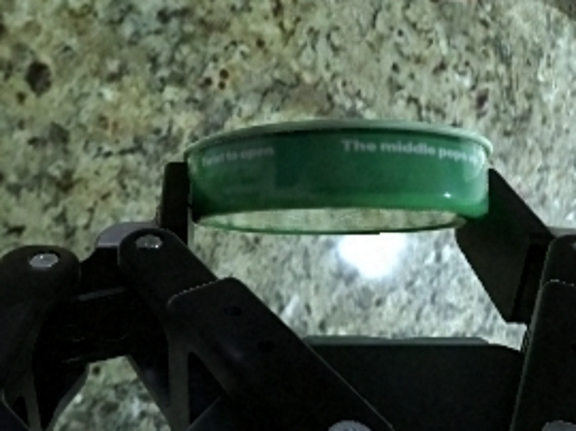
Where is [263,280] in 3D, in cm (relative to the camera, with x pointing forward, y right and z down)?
(27.4, -1.1, 2.8)

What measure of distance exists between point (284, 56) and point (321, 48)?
0.071 feet

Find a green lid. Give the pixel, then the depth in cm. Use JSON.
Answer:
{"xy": [327, 180], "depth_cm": 12.1}

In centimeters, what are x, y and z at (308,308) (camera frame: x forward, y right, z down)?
(28.8, 0.8, 4.1)

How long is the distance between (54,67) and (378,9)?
16.5cm

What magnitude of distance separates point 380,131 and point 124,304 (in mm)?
58

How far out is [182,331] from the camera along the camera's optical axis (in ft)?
0.311

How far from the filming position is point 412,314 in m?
0.326

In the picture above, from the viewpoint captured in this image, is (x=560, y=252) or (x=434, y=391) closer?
(x=434, y=391)

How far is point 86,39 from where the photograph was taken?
229mm

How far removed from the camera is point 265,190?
0.409ft

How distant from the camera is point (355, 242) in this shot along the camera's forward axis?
305mm

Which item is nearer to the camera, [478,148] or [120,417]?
[478,148]

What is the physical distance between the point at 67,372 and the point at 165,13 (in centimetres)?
17.1

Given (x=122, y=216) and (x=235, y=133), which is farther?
(x=122, y=216)

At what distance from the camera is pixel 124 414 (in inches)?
9.38

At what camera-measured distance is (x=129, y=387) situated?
9.42 inches

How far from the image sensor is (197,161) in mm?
140
